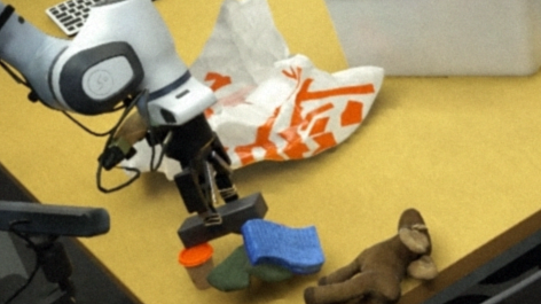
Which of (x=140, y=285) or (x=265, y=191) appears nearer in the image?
(x=140, y=285)

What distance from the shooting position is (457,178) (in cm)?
200.4

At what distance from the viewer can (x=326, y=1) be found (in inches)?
91.69

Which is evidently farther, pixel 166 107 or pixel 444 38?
pixel 444 38

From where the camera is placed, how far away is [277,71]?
221.4cm

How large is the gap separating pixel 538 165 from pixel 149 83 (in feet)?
1.91

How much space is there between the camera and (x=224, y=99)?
2423 mm

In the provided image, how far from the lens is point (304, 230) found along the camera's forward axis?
6.199 ft

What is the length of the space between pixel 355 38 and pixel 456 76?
0.624ft

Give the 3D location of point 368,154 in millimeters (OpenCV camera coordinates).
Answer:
(155, 4, 2144)

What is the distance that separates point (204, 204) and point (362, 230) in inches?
9.88

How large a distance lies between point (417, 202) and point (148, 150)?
0.47 meters

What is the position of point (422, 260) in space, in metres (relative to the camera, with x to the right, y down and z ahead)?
(0.206, 0.148, 1.824)

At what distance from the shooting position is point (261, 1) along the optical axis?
227.7 centimetres

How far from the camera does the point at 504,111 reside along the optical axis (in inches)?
83.97

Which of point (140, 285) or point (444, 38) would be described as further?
point (444, 38)

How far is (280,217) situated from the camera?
2058mm
